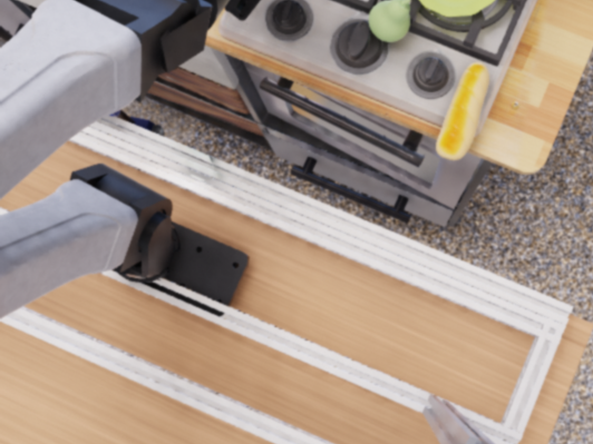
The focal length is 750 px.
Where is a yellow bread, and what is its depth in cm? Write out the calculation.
Pixel: (465, 95)
Opposite edges: (448, 159), (482, 63)
Size in the image = sqrt((482 - 448)^2 + (159 - 63)^2) = 102 px
Actual size ≈ 10.0 cm
Depth = focal length * actual size / size in the image = 750 * 10.0 / 102 = 73.5 cm
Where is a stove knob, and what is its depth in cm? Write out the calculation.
Pixel: (362, 48)
Opposite edges: (344, 28), (372, 64)
Size in the image = sqrt((372 - 344)^2 + (64 - 28)^2) = 46 px
Actual size ≈ 4.6 cm
Depth = focal length * actual size / size in the image = 750 * 4.6 / 46 = 75.0 cm
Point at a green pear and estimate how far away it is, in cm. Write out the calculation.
Pixel: (382, 21)
Opposite edges: (389, 0), (389, 42)
Size in the image = 42 - 0 = 42 px
Actual size ≈ 4.1 cm
Depth = focal length * actual size / size in the image = 750 * 4.1 / 42 = 73.2 cm
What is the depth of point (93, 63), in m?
0.44
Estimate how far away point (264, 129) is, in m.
1.13
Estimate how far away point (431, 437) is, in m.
0.73
